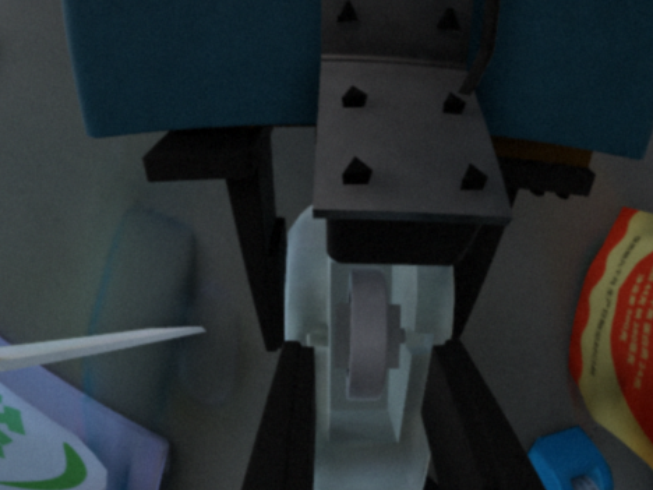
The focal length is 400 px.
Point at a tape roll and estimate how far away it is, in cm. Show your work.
Location: (374, 291)
Endpoints: (366, 400), (369, 266)
Size in pixels = sqrt((369 - 366)**2 + (400 - 266)**2) = 134 px
Actual size ~ 3.7 cm
Distance from the camera = focal length * actual size / size in pixels = 400 * 3.7 / 134 = 11.0 cm
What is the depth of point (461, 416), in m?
0.068
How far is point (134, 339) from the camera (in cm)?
16.7
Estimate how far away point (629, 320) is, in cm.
18.8
